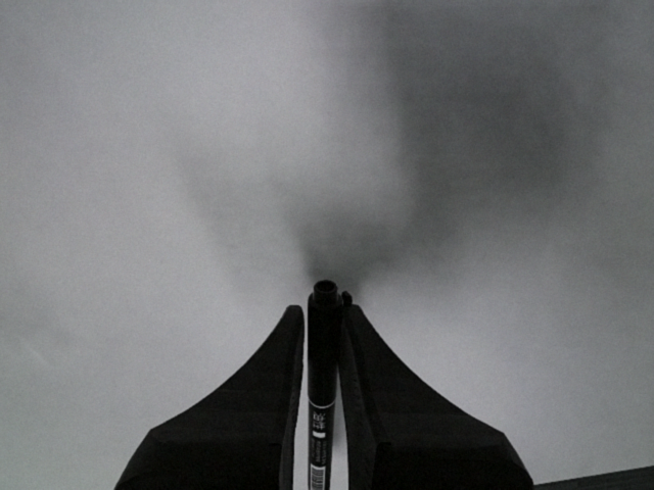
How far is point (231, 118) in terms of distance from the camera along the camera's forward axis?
0.384 ft

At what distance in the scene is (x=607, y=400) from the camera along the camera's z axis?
0.599ft

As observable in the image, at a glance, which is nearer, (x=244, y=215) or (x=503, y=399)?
(x=244, y=215)

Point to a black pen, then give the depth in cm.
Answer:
(324,455), 14.2 cm

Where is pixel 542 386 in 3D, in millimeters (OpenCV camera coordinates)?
(109, 72, 178)

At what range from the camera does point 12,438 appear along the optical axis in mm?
205

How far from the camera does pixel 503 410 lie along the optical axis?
0.187m

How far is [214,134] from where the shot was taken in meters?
0.119

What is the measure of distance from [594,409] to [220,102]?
0.233 metres

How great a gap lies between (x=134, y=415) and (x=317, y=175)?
0.562 feet

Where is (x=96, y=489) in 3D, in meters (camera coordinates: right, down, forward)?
(-0.152, 0.161, 0.231)

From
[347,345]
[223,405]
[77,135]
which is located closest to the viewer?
[223,405]

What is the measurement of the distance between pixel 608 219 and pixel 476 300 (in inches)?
2.24

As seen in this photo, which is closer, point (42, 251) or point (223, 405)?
point (223, 405)

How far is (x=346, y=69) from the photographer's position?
0.109 metres

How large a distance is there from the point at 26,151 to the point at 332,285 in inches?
4.61

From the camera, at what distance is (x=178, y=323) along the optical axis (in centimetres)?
16.1

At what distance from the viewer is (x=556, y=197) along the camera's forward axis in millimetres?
129
